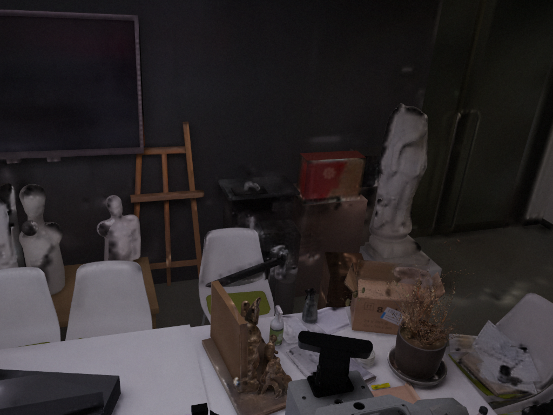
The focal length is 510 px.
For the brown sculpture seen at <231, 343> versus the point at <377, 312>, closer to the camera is the brown sculpture seen at <231, 343>.
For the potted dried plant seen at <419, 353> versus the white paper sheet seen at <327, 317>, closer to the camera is the potted dried plant.
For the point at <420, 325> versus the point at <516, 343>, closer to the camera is the point at <420, 325>.
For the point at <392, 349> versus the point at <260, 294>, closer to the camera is the point at <392, 349>.
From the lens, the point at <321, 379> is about 3.8 ft away.
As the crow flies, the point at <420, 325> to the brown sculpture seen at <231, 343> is 2.8 ft.
